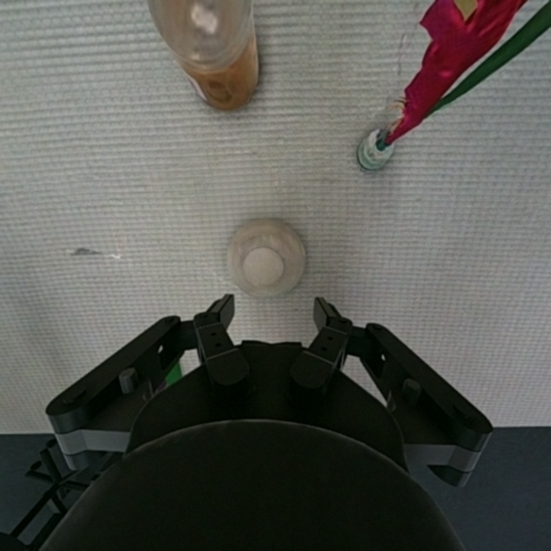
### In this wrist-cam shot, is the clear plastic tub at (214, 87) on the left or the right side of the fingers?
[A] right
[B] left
[B]

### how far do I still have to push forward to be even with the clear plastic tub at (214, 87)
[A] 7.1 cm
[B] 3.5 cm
[A]

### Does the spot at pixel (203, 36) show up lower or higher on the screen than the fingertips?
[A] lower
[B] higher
[B]

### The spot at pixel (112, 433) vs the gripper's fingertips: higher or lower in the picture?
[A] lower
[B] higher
[A]

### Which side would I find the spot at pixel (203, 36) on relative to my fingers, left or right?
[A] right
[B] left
[B]

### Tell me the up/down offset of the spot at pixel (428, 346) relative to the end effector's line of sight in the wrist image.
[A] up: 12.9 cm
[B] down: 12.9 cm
[B]

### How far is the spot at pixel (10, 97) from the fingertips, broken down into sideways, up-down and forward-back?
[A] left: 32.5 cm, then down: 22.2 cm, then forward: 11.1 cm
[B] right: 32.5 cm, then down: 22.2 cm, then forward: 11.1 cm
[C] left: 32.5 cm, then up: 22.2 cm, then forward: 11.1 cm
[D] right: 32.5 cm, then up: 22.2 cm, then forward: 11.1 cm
[C]

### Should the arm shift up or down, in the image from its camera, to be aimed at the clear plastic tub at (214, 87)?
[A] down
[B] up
[B]

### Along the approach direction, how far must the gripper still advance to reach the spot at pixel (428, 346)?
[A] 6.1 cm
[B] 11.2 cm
[B]

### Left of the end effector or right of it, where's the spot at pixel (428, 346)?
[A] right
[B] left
[A]

